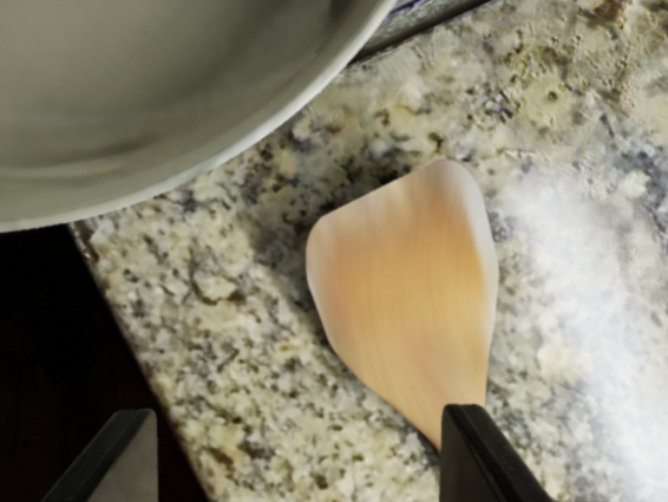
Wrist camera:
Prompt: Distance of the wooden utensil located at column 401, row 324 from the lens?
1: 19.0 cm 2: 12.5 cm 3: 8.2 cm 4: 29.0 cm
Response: 4

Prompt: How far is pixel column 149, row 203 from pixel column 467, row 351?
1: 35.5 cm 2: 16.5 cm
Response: 2

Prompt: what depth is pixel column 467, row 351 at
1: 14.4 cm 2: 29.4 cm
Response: 2

